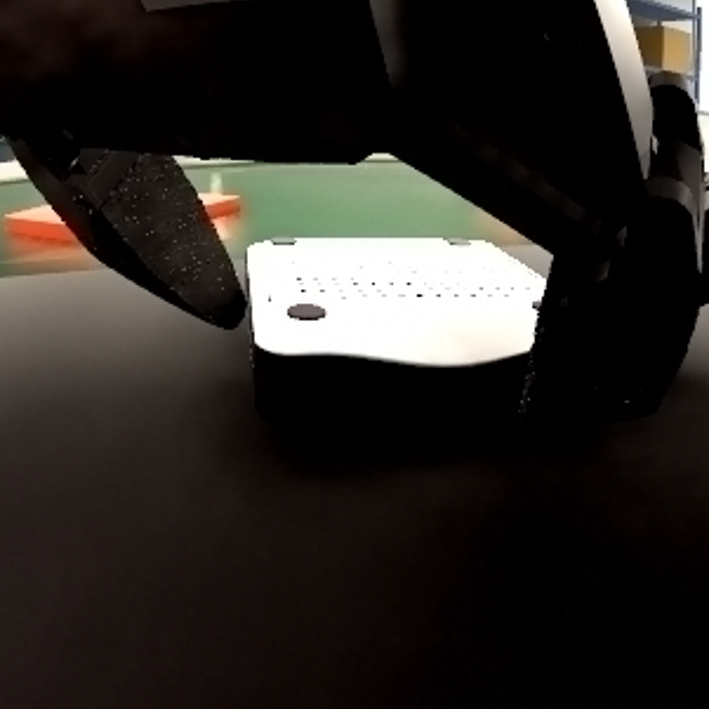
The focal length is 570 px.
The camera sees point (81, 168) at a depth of 116 mm.
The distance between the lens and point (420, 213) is 442 mm.
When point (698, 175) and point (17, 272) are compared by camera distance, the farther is point (17, 272).
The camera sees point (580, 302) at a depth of 79 mm.
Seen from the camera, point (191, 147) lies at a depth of 61 mm.
